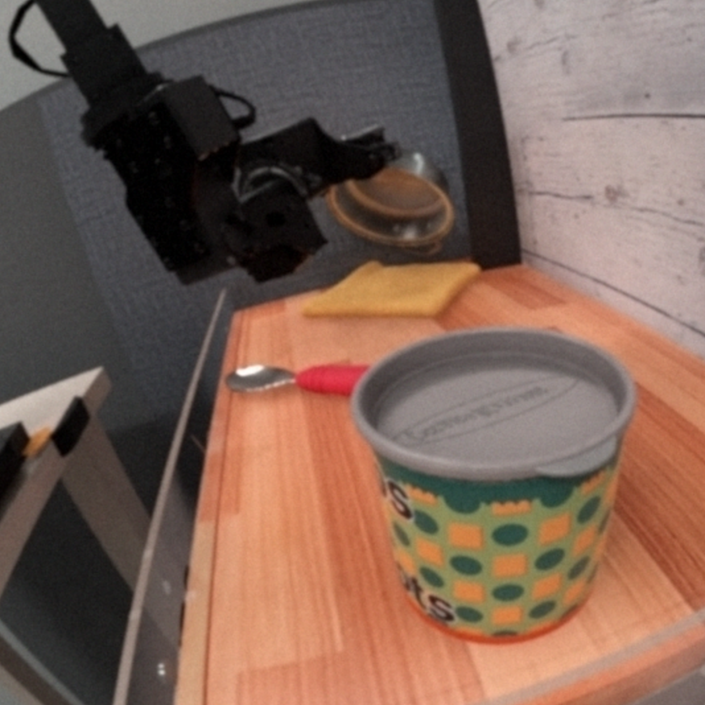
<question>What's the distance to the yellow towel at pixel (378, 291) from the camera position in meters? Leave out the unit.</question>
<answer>0.372</answer>
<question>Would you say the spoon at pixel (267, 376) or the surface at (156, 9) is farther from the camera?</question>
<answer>surface at (156, 9)</answer>
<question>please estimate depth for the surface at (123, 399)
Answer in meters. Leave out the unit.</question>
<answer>0.473</answer>
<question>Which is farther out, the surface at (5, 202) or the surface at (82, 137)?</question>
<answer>surface at (5, 202)</answer>
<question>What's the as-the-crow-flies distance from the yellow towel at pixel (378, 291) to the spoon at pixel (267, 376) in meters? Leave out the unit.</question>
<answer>0.126</answer>
